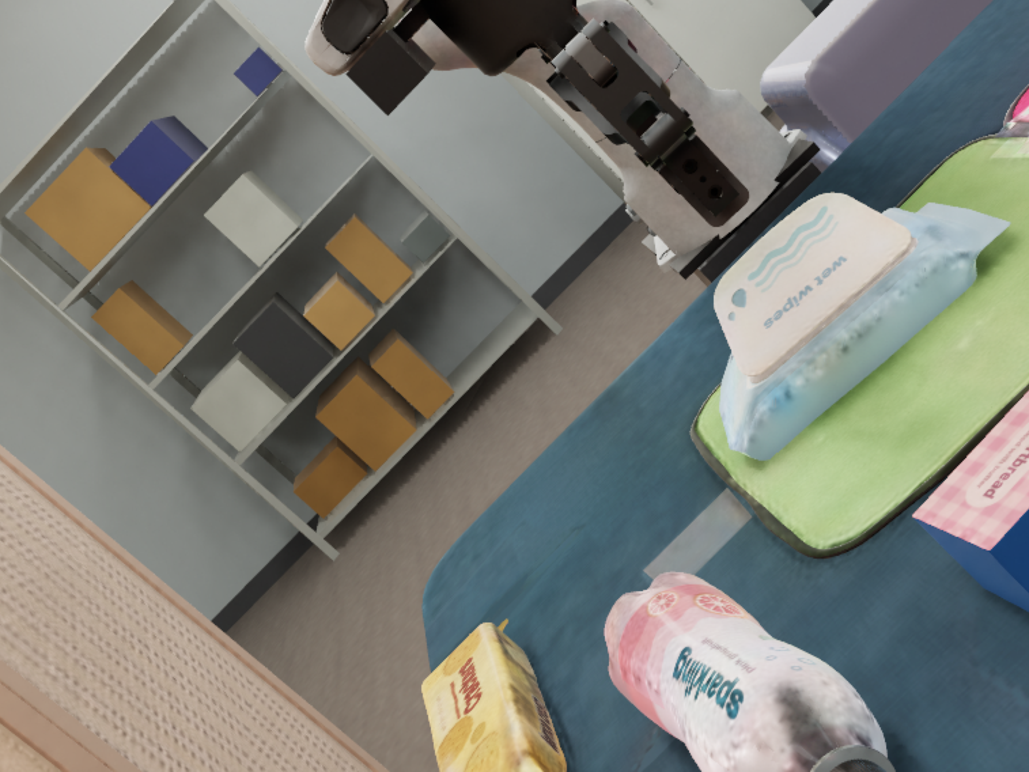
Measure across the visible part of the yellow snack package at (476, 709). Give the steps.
Physical size ≈ 6.8 cm
Opposite edges: (429, 721), (540, 693)
Apparent size = √((540 − 429)² + (721 − 693)²) = 114 px
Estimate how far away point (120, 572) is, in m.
1.362
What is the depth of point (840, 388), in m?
0.697
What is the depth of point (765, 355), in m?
0.715
